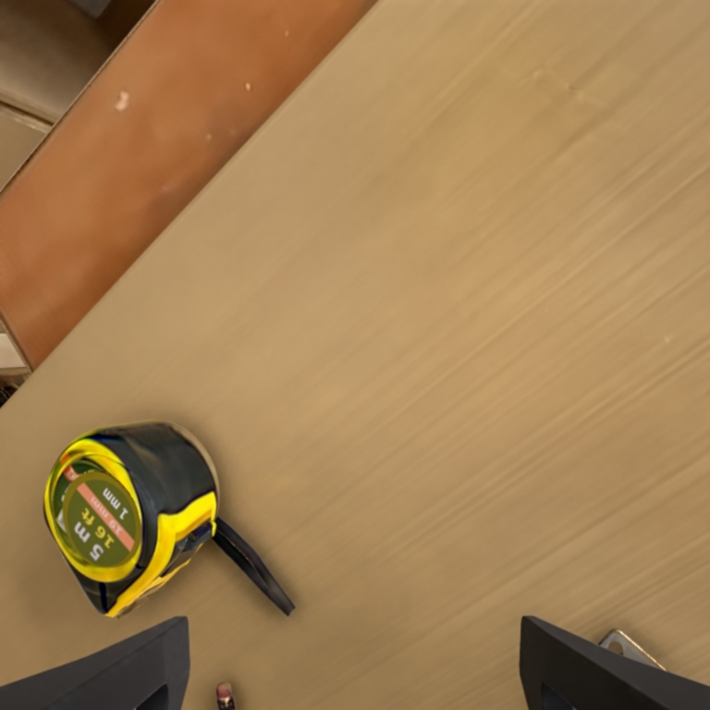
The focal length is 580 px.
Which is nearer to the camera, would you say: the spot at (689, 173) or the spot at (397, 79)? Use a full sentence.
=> When the spot at (689, 173) and the spot at (397, 79) are compared by distance to the camera, the closer is the spot at (689, 173).
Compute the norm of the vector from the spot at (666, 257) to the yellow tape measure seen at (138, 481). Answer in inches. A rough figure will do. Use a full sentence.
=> Measured point to point, the spot at (666, 257) and the yellow tape measure seen at (138, 481) are 8 inches apart.
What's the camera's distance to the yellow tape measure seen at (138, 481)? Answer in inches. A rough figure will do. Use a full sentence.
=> The yellow tape measure seen at (138, 481) is at a depth of 9 inches.
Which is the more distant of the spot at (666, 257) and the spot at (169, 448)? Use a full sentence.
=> Checking the spot at (666, 257) against the spot at (169, 448), the farther from the camera turns out to be the spot at (169, 448).
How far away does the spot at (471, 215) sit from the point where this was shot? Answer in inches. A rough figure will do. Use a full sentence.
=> Along the camera's viewing axis, the spot at (471, 215) is 8 inches out.
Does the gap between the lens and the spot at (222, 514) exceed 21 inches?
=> no
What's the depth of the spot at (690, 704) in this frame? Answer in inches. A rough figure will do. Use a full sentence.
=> The distance from the camera to the spot at (690, 704) comes out to 3 inches.
